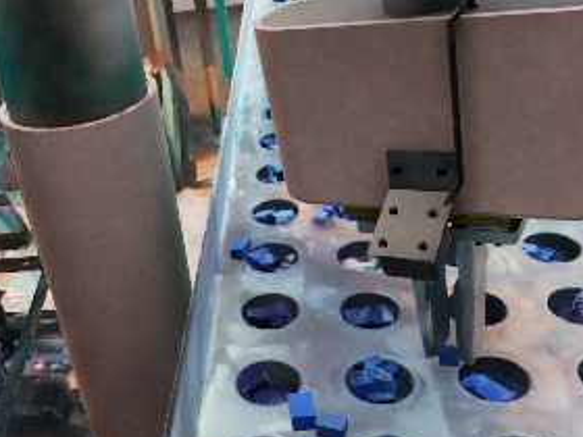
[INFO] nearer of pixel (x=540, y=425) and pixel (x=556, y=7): Pixel (x=556, y=7).
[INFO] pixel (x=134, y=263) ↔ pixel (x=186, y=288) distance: 10.6 centimetres.
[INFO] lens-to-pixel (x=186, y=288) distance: 97.3 centimetres.
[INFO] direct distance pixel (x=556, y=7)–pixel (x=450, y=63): 3.8 centimetres.
